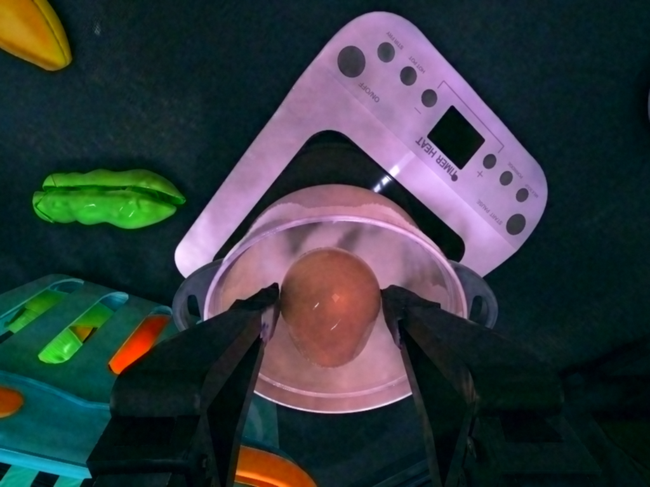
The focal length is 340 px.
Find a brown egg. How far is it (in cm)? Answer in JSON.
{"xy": [322, 289], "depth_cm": 12.8}
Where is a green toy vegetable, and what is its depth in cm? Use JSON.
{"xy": [171, 191], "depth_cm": 19.9}
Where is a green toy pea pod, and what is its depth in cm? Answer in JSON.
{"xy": [91, 202], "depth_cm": 18.7}
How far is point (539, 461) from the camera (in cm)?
6.7
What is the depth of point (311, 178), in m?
0.17
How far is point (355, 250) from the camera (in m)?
0.19
